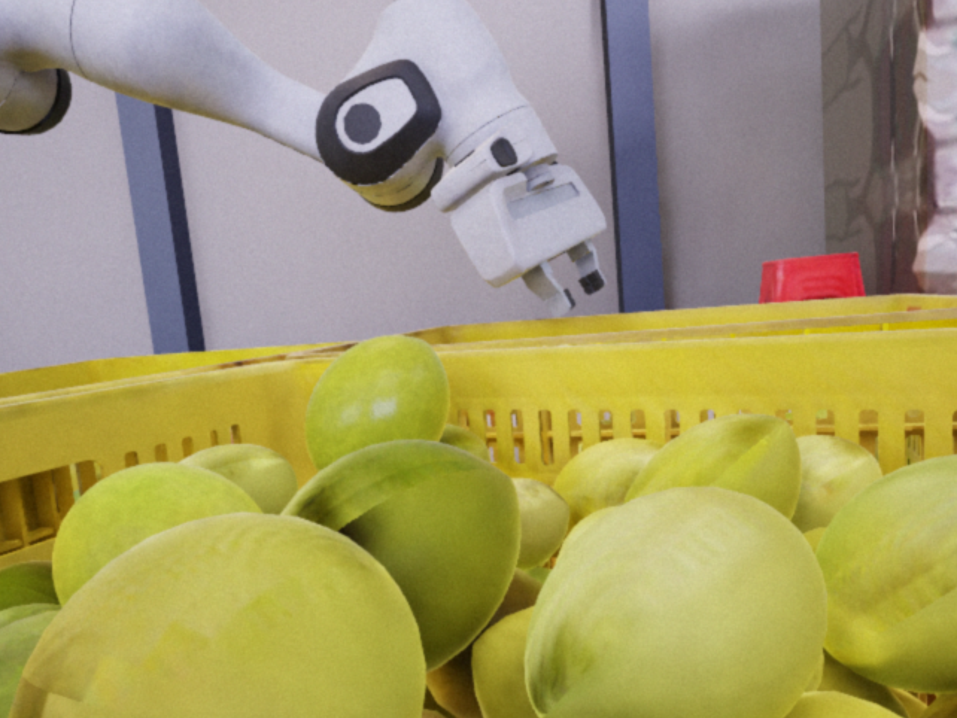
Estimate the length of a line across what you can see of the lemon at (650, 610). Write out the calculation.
Physical size ≈ 5.0 cm
Opposite edges: (548, 576), (816, 667)
Size in pixels = √((816 - 548)² + (667 - 576)²) = 283 px
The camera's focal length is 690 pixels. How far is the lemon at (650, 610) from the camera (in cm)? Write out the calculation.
Depth = focal length × physical size / size in pixels = 690 × 5.0 / 283 = 12.2 cm
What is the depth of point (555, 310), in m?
0.593
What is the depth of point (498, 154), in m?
0.544
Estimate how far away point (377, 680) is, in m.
0.113
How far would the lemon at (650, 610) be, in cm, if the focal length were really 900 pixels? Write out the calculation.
Depth = focal length × physical size / size in pixels = 900 × 5.0 / 283 = 15.9 cm
